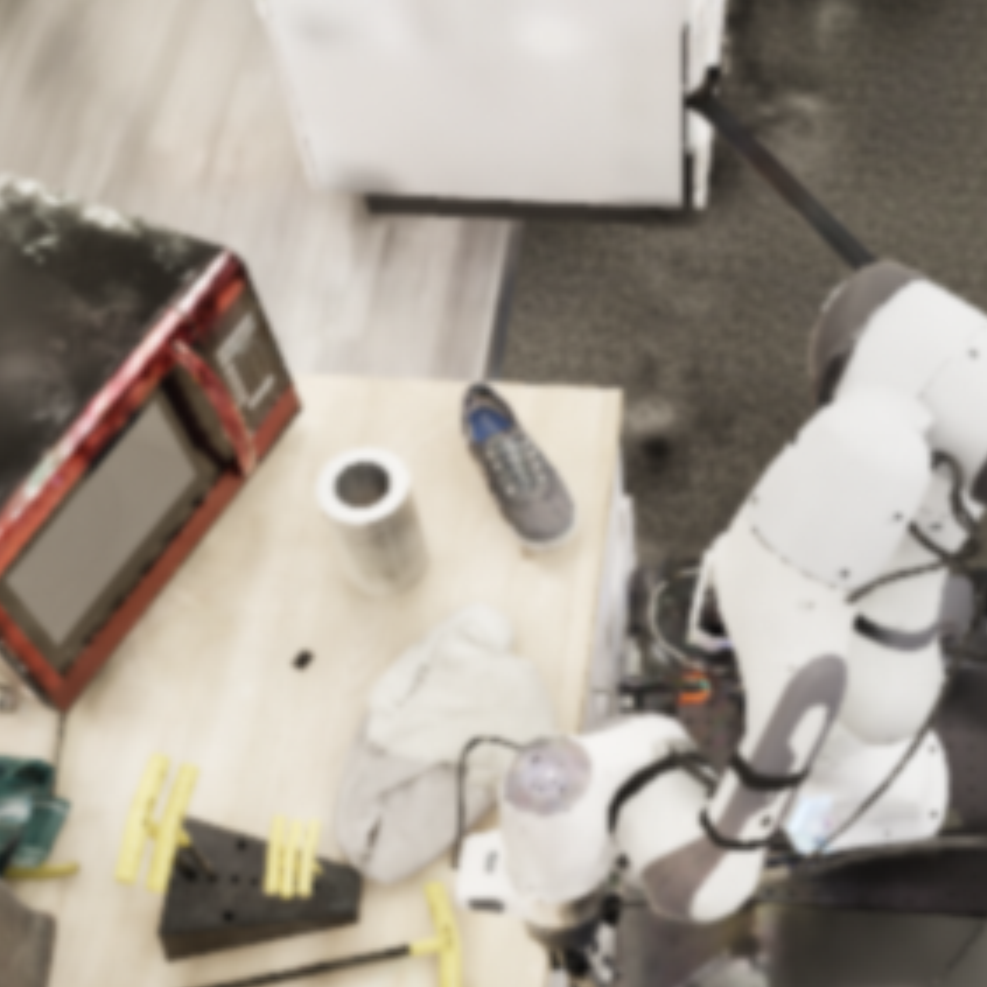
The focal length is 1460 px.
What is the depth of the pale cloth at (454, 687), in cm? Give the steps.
Real span ≈ 18.4 cm
Endpoints: (371, 715), (531, 662)
Apparent span = √((531 - 371)² + (715 - 662)²) = 169 px
Depth = focal length · real span / apparent span = 1460 · 18.4 / 169 = 159.0 cm
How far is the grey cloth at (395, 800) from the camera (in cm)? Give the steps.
Real span ≈ 13.4 cm
Endpoints: (354, 867), (421, 760)
Apparent span = √((421 - 354)² + (867 - 760)²) = 126 px
Depth = focal length · real span / apparent span = 1460 · 13.4 / 126 = 155.3 cm
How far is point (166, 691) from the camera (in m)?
1.655
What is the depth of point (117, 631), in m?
1.633
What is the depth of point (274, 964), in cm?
149.4
